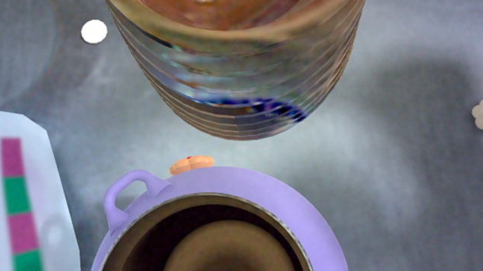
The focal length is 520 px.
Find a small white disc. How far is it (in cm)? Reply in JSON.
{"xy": [95, 29], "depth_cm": 32.1}
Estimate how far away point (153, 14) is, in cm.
17.2
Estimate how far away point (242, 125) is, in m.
0.225
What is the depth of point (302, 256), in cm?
16.0
